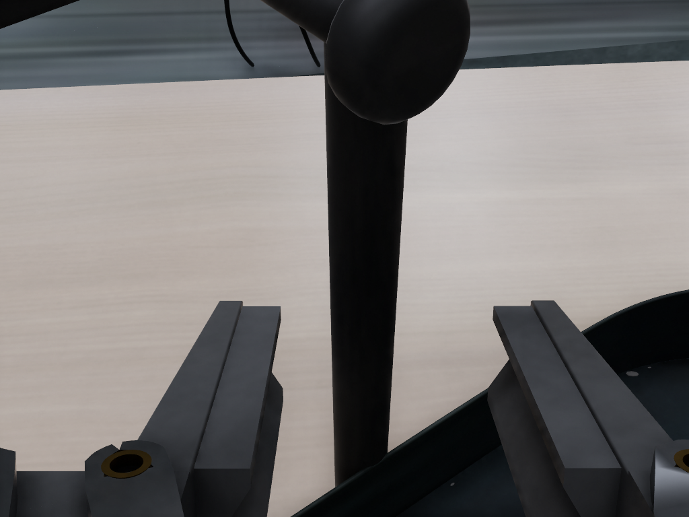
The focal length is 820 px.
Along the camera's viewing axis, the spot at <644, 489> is 4.0 inches out.
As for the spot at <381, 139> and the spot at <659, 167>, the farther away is the spot at <659, 167>.
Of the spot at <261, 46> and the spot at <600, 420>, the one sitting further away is the spot at <261, 46>.
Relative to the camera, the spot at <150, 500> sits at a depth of 3.6 inches.
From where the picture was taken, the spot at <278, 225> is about 11.3 inches away.
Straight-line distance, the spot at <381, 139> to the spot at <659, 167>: 8.9 inches.
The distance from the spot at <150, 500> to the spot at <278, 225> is 7.8 inches.
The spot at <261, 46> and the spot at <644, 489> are 50.8 inches apart.
